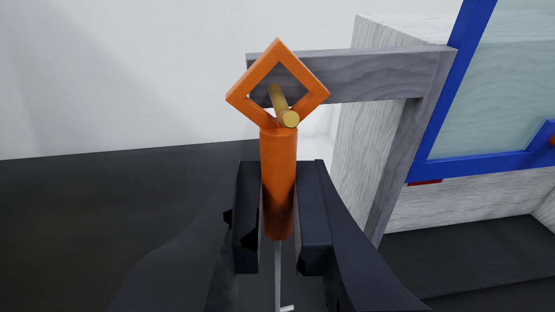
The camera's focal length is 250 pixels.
(1) Give the depth of the surface at [254, 284] relative to the camera. Answer in a sentence.
Solution: Along the camera's viewing axis, the surface at [254, 284] is 296 mm out.
(2) Camera distance of the hook near [277, 179]? Answer in a sentence.
Solution: The camera's distance to the hook near [277, 179] comes out to 100 mm.
(3) depth of the surface at [477, 298]
Answer in a sentence.
Solution: The camera sees the surface at [477, 298] at a depth of 283 mm.
(4) The surface at [485, 273] vs the surface at [464, 171]: is the first one nearer the camera?
Solution: No.
(5) depth of the surface at [153, 295]
Answer in a sentence.
Solution: From the viewpoint of this photo, the surface at [153, 295] is 52 mm away.
